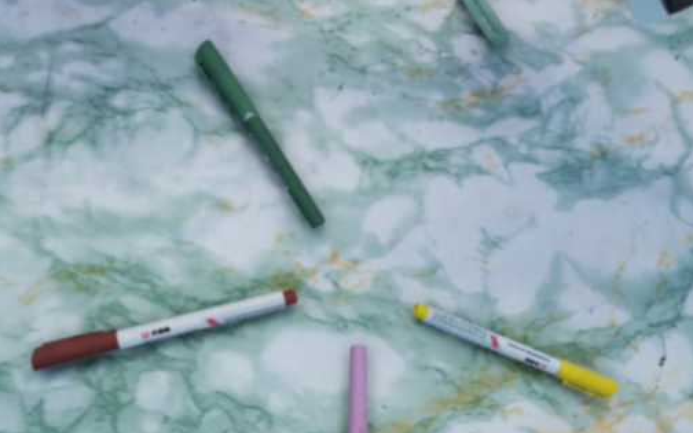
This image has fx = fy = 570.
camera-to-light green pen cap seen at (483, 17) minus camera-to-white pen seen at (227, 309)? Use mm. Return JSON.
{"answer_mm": 93}
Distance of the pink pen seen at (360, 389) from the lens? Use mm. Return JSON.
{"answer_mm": 331}
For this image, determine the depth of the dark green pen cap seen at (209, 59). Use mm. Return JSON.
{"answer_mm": 360}
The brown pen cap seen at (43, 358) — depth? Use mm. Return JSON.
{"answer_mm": 296}
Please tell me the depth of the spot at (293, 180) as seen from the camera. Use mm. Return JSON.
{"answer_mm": 353}
